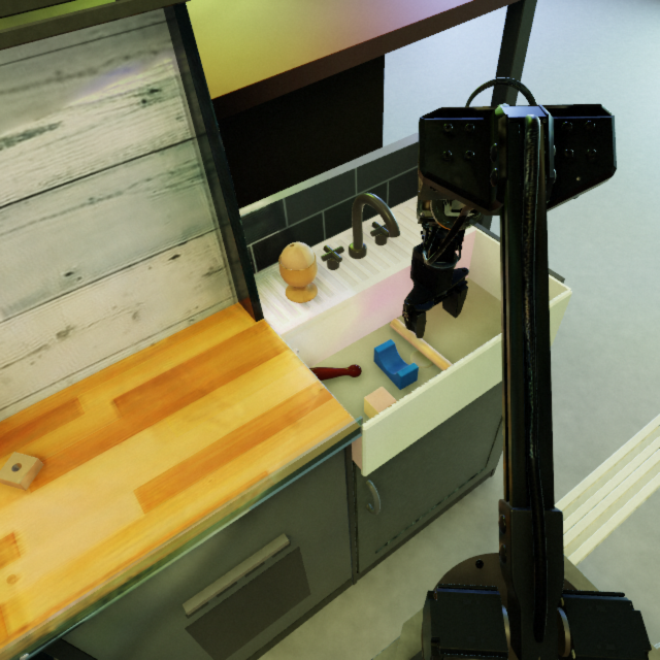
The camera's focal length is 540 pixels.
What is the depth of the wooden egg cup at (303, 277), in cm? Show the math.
Physical span ≈ 3.9 cm
Opposite edges: (283, 279), (315, 277)
Span in pixels = √((315 - 283)² + (279 - 277)²) = 32 px
Distance = focal length · physical span / span in pixels = 540 · 3.9 / 32 = 65.8 cm
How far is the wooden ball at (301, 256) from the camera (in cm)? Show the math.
Physical span ≈ 4.0 cm
Opposite edges: (281, 256), (314, 256)
Span in pixels = 314 - 281 = 33 px
Distance = focal length · physical span / span in pixels = 540 · 4.0 / 33 = 65.5 cm
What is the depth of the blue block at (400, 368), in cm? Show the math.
Physical span ≈ 6.6 cm
Opposite edges: (379, 345), (412, 382)
Span in pixels = √((412 - 379)² + (382 - 345)²) = 50 px
Distance = focal length · physical span / span in pixels = 540 · 6.6 / 50 = 71.3 cm
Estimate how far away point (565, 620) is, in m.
0.252
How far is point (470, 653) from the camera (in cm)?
24.5
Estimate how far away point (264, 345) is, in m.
0.650
